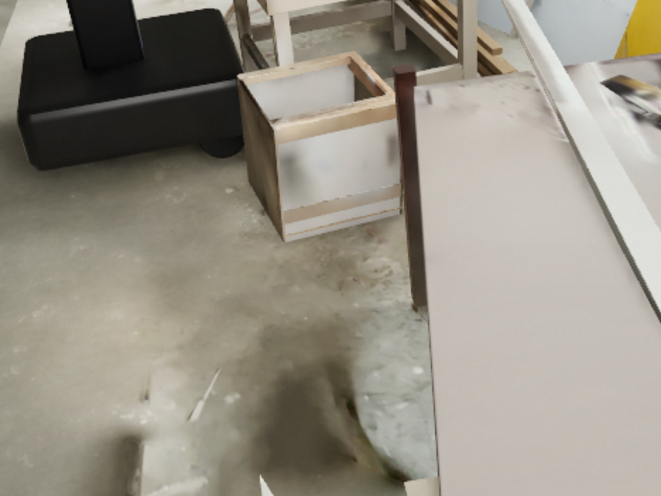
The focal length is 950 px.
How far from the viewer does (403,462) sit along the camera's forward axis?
5.627ft

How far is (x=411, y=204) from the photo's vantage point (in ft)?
6.338

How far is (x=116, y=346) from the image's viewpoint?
2031 mm

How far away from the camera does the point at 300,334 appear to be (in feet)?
6.643

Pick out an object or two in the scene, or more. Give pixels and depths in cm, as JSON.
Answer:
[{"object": "open wooden box", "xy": [338, 161], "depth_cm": 221.7}]

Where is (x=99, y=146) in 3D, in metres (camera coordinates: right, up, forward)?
(-0.595, 0.262, 2.467)

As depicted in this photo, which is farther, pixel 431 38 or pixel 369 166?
pixel 431 38

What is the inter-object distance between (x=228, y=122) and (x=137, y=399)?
2.912ft

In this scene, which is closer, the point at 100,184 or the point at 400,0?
the point at 100,184

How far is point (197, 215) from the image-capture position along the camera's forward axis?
7.970ft

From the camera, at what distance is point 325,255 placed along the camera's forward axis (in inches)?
88.68

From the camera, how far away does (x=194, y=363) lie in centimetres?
197.1

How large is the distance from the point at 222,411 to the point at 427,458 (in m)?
0.412

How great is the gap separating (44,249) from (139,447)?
2.476 ft

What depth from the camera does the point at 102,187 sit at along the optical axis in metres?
2.574

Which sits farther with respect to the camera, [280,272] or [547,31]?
[547,31]

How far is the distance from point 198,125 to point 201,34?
360 mm

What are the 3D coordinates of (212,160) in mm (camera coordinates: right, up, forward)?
(-327, 243, 2653)
